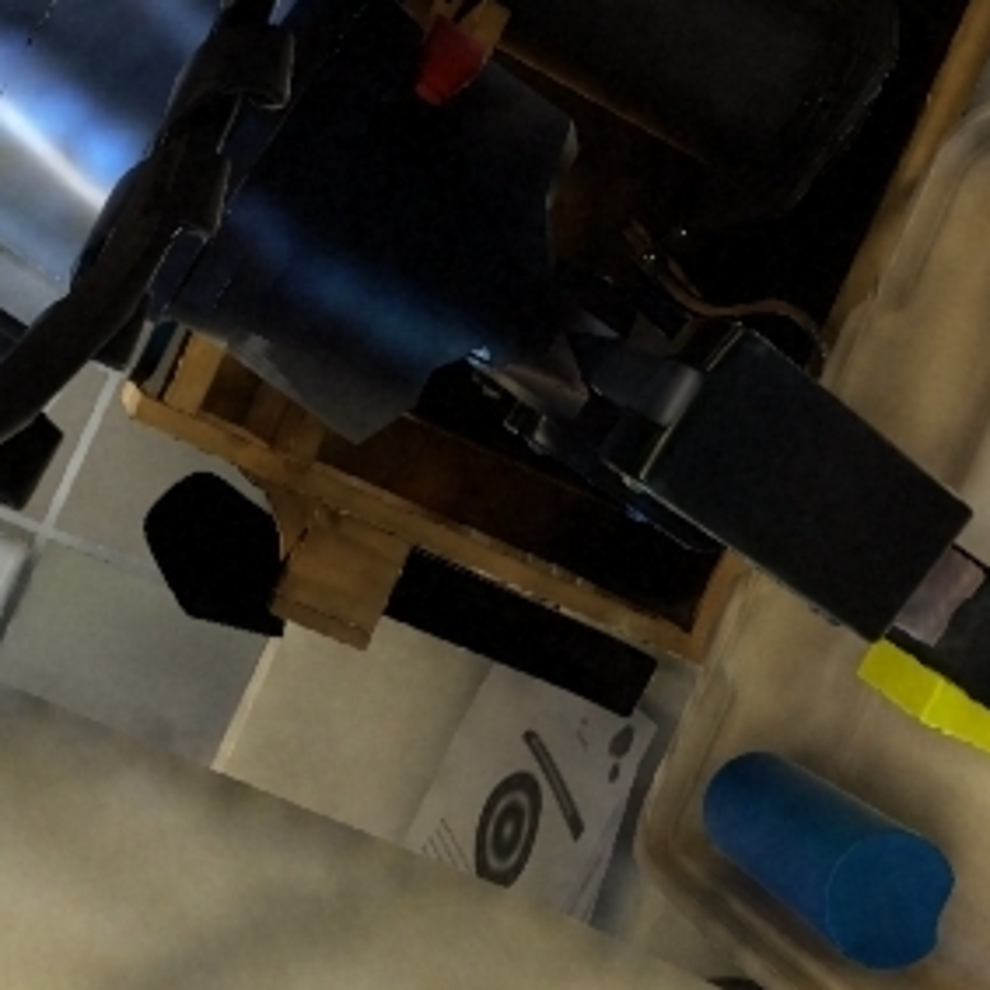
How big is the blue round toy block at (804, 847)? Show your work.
Actual size ≈ 6.3 cm
Endpoints: (706, 789), (937, 927)
Size in pixels = √((937 − 706)² + (927 − 789)²) = 269 px
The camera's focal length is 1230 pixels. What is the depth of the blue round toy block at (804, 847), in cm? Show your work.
Distance from the camera = focal length × actual size ÷ size in pixels = 1230 × 6.3 ÷ 269 = 28.8 cm
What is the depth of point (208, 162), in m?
0.138
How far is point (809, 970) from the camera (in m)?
0.261
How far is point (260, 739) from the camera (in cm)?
49.8
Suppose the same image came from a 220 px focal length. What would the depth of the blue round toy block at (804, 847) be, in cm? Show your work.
Distance from the camera = focal length × actual size ÷ size in pixels = 220 × 6.3 ÷ 269 = 5.2 cm
